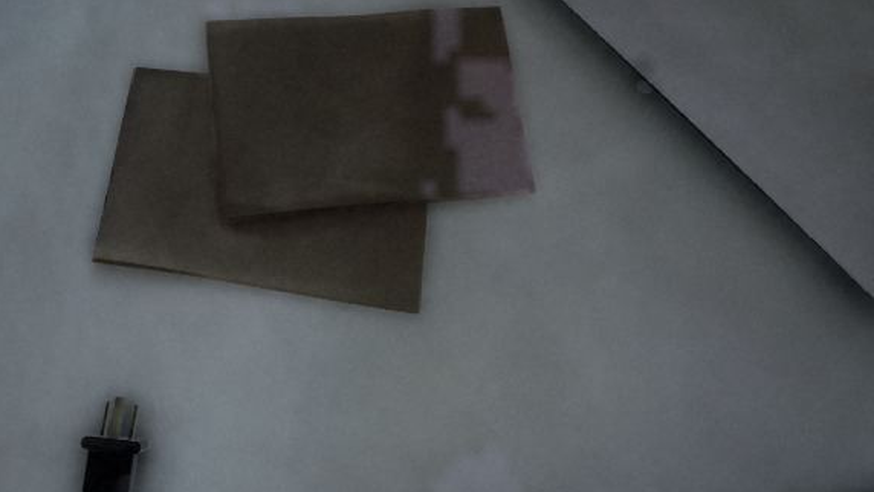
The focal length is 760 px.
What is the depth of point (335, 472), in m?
0.377
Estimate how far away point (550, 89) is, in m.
0.424
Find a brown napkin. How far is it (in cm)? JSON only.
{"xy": [307, 144], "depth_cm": 39.5}
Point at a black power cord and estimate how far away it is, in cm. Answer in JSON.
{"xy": [115, 463], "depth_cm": 34.6}
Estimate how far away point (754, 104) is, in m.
0.367
